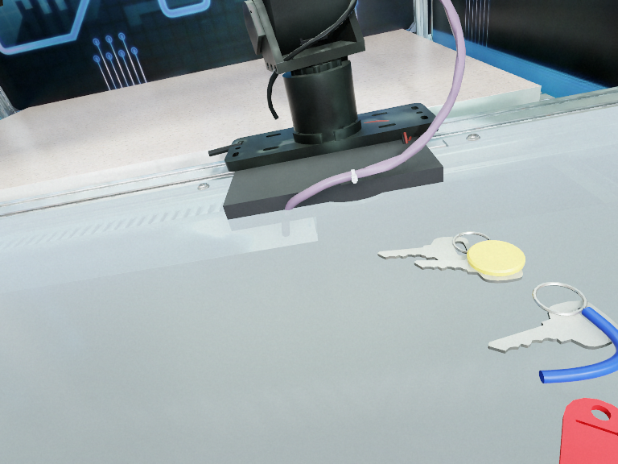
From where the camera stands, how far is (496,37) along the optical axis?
0.671 metres

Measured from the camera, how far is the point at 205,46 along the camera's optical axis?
1.049 meters

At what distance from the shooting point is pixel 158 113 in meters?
0.713

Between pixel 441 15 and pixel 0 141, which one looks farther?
pixel 441 15

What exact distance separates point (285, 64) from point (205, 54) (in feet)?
2.841

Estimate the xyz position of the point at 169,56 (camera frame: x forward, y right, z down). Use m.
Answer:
(1.061, -0.387, -0.485)

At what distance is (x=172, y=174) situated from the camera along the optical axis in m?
0.433

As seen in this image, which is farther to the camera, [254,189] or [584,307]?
[254,189]

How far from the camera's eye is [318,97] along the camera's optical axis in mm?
328

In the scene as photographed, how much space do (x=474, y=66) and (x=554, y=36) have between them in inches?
3.98

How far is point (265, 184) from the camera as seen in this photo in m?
0.322

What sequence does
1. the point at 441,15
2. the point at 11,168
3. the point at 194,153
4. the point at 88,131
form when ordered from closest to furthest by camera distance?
the point at 194,153
the point at 11,168
the point at 88,131
the point at 441,15

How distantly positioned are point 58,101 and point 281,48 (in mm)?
1068

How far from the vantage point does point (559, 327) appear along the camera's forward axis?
165 millimetres

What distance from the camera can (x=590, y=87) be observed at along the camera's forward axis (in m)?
0.460

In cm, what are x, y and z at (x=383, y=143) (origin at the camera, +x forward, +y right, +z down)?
(34.7, 6.7, -8.0)

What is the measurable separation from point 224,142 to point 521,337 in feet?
1.353

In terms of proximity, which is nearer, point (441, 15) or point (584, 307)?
point (584, 307)

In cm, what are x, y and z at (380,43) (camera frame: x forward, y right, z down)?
(90.7, 16.9, -44.7)

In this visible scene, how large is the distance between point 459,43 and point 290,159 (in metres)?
0.165

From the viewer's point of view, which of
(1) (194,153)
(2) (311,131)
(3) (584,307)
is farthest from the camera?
(1) (194,153)

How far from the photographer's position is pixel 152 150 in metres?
0.520

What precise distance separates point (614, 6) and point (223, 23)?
886 mm
